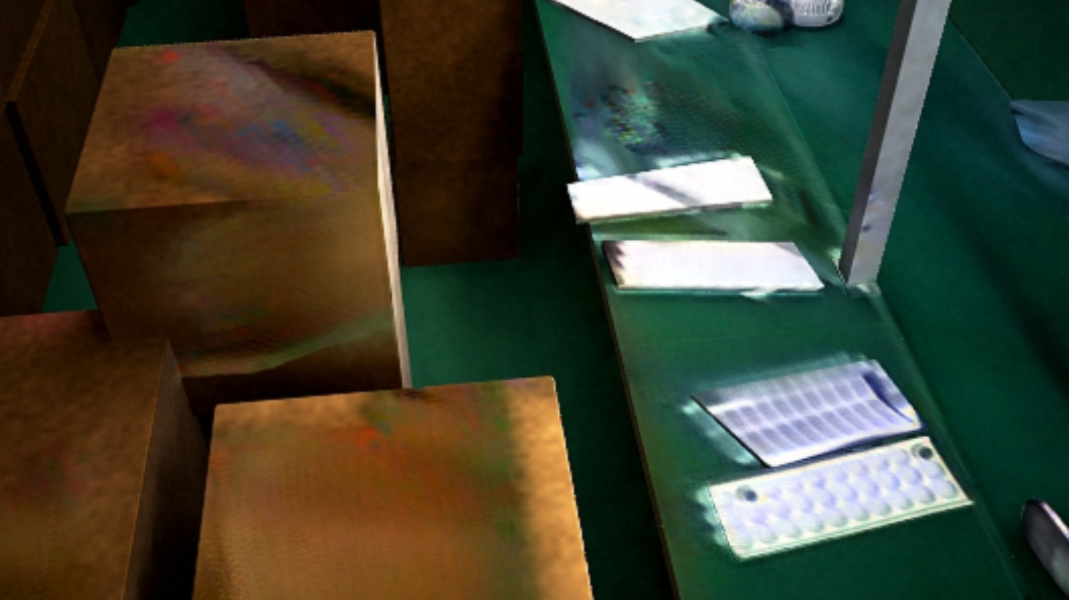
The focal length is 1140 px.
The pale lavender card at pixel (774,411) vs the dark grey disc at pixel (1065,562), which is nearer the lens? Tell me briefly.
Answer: Closer: the dark grey disc
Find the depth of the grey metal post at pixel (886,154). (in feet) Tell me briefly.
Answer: Depth: 4.6 ft.
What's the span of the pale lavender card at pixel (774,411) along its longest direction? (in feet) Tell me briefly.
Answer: Roughly 0.7 ft.
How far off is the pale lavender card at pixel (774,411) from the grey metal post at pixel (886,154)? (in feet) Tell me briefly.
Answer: About 1.1 ft apart.
